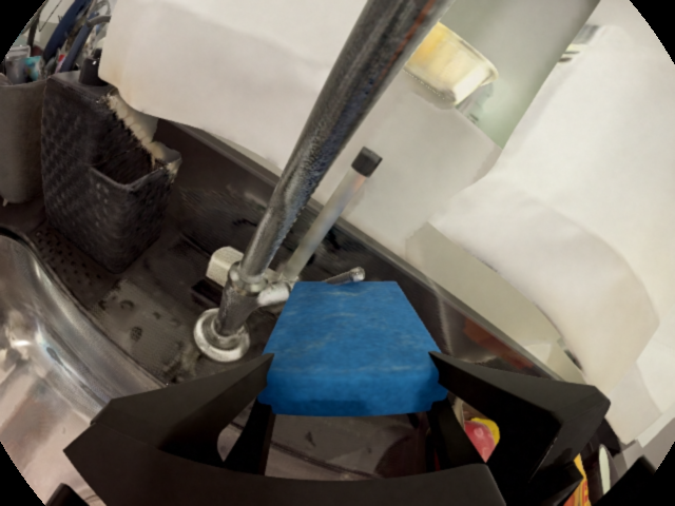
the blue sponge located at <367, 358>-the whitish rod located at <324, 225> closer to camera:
The blue sponge.
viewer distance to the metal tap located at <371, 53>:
1.8 inches.
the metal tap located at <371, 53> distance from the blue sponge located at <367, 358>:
3.8 inches.
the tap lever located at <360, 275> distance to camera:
6.5 inches.
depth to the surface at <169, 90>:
3.2 inches.
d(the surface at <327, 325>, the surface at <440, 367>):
2.2 inches.
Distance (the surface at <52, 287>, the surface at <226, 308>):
7.2 inches.
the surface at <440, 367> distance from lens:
3.3 inches.
